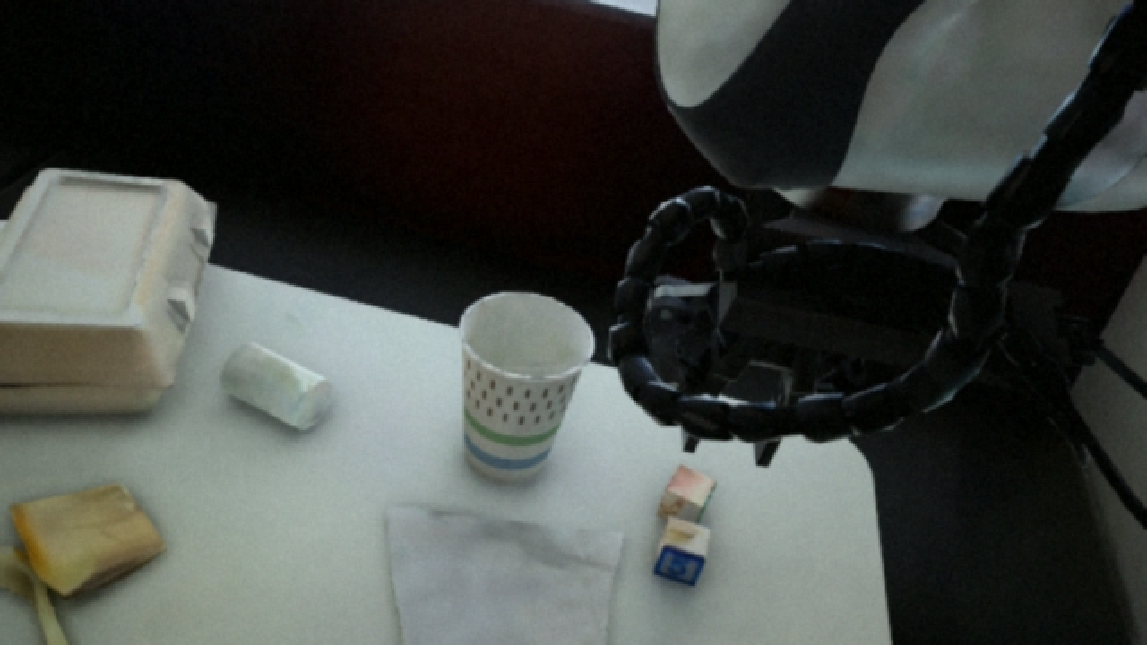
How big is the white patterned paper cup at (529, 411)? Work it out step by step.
Actual size ≈ 13.0 cm
Endpoints: (524, 292), (532, 478)
Size in the image = √((532 - 524)² + (478 - 292)²) = 186 px
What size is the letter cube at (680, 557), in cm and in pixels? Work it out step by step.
Actual size ≈ 3.9 cm
Endpoints: (673, 580), (691, 522)
Size in the image = √((691 - 673)² + (580 - 522)²) = 61 px
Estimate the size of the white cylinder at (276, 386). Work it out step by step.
Actual size ≈ 7.5 cm
Endpoints: (225, 360), (324, 410)
Size in the image = √((324 - 225)² + (410 - 360)²) = 111 px
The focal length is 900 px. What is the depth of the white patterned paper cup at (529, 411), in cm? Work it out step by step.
Distance from the camera = focal length · actual size / size in the image = 900 · 13.0 / 186 = 62.9 cm
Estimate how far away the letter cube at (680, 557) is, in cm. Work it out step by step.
Distance from the camera = focal length · actual size / size in the image = 900 · 3.9 / 61 = 57.5 cm
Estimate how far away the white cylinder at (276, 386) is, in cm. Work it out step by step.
Distance from the camera = focal length · actual size / size in the image = 900 · 7.5 / 111 = 60.8 cm
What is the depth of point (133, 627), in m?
0.501
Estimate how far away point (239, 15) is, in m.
1.202
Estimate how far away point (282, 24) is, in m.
1.196
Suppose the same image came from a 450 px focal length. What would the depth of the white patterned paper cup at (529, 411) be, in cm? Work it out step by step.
Distance from the camera = focal length · actual size / size in the image = 450 · 13.0 / 186 = 31.5 cm
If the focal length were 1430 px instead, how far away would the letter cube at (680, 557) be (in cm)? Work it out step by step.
Distance from the camera = focal length · actual size / size in the image = 1430 · 3.9 / 61 = 91.4 cm
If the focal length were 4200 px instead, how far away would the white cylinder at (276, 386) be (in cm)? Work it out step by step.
Distance from the camera = focal length · actual size / size in the image = 4200 · 7.5 / 111 = 283.8 cm
